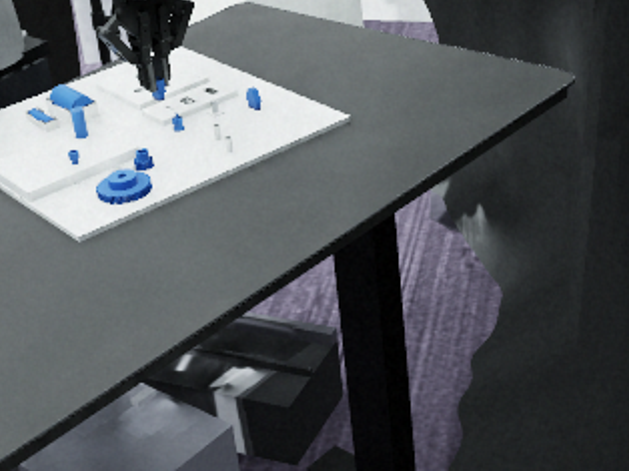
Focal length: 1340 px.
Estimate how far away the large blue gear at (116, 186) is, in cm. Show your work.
Real span ~ 6.5 cm
Endpoints: (96, 186), (151, 186)
Span in the image = 151 - 96 = 55 px
Depth = focal length * real span / span in the image = 1340 * 6.5 / 55 = 158.4 cm
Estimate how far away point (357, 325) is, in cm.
194.2
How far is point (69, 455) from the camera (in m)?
2.076
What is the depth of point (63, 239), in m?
1.451
